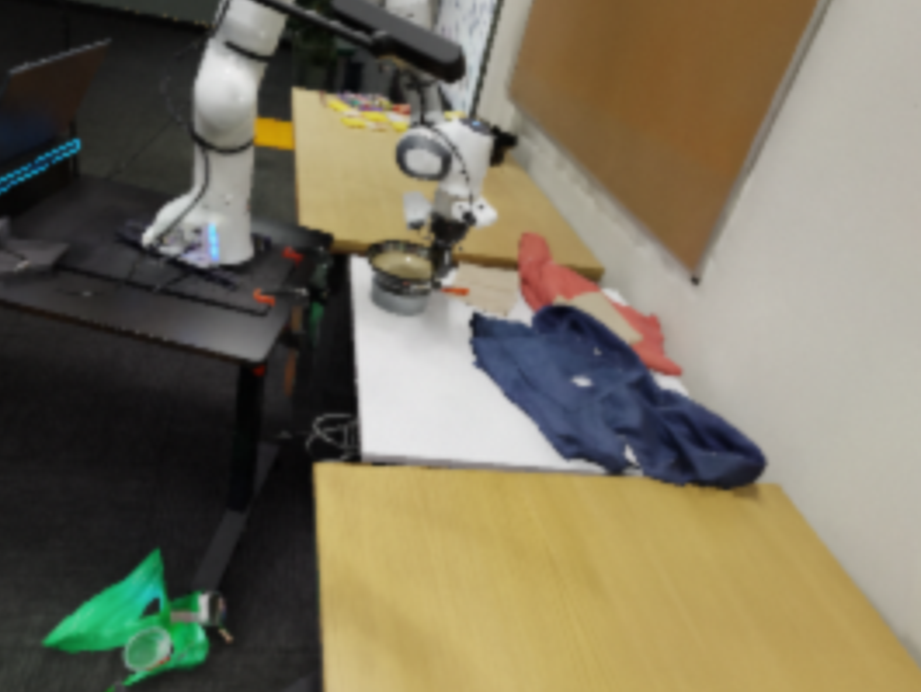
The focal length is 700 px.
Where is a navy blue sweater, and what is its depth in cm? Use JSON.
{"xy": [616, 432], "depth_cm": 137.8}
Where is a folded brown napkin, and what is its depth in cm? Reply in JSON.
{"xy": [502, 286], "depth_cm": 185.2}
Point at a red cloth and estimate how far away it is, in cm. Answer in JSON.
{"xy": [533, 283], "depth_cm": 181.1}
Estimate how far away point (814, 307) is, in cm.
133.9
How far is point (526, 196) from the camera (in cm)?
242.4
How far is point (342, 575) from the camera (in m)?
1.01
